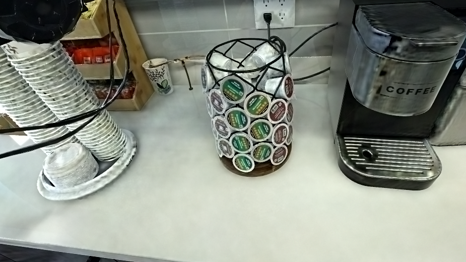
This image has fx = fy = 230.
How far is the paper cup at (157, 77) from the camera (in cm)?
84.1
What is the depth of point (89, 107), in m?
0.517
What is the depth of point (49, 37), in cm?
20.8
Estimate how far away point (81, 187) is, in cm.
53.0
